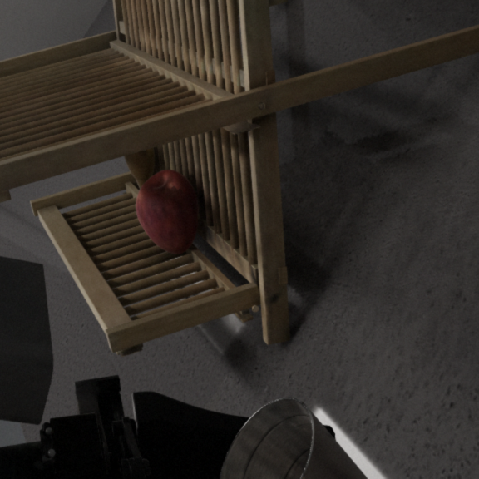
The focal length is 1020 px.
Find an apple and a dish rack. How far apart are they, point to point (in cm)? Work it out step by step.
Apple: at (177, 201), depth ≈ 87.7 cm
Dish rack: at (19, 109), depth ≈ 89.6 cm
Difference across the image ≈ 16.0 cm
Depth difference = 89.6 - 87.7 = 1.9 cm
Distance = √(difference across the image² + depth difference²) = √(16.0² + 1.9²) = 16.1 cm
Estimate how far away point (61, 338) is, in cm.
118.8
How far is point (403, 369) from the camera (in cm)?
66.3
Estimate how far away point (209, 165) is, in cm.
84.9
